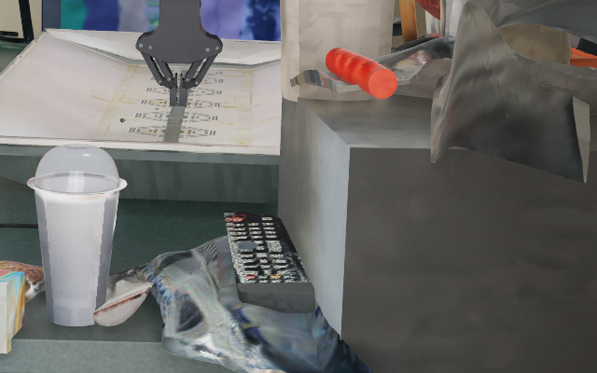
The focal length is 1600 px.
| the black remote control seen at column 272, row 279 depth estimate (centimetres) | 109.7 |
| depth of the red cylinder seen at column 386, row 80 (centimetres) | 101.5 |
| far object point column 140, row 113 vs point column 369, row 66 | point column 140, row 113 |
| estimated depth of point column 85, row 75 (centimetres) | 194.9 |
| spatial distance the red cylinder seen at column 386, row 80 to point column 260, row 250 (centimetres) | 19.6 |
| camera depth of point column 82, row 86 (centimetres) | 187.9 |
